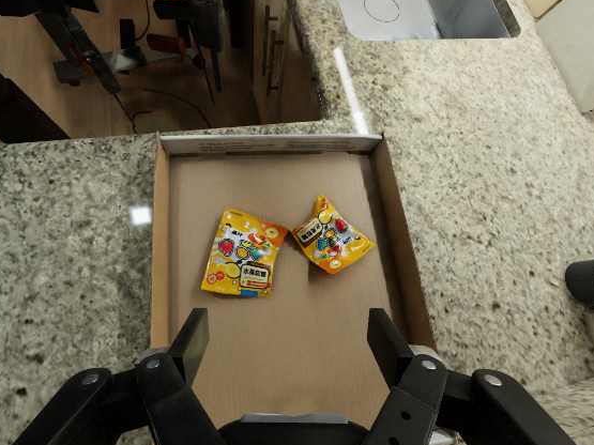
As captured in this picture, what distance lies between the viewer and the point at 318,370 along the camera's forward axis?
298 millimetres

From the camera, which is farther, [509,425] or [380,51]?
[380,51]

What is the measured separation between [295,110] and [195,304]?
1.904 ft

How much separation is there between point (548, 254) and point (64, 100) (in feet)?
6.39

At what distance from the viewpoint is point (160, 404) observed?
6.3 centimetres

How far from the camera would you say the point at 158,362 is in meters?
0.08

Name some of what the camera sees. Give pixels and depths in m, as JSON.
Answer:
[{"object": "orange snack packet", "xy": [242, 269], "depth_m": 0.306}, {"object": "black bottle", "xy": [589, 279], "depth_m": 0.388}]

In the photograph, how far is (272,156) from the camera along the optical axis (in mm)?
391

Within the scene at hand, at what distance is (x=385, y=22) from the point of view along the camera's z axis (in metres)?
0.79

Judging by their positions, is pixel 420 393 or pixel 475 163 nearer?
pixel 420 393

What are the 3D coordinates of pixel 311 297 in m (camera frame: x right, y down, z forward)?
(0.018, 0.106, 0.328)

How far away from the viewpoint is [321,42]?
498 millimetres

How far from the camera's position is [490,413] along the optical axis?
7.6cm

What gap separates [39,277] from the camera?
27.6cm

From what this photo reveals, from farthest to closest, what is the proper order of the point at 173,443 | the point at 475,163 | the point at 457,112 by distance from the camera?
the point at 457,112 → the point at 475,163 → the point at 173,443

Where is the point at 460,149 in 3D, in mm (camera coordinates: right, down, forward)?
(284, -121, 472)

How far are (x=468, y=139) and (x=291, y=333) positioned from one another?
1.506ft

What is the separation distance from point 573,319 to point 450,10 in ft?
2.71
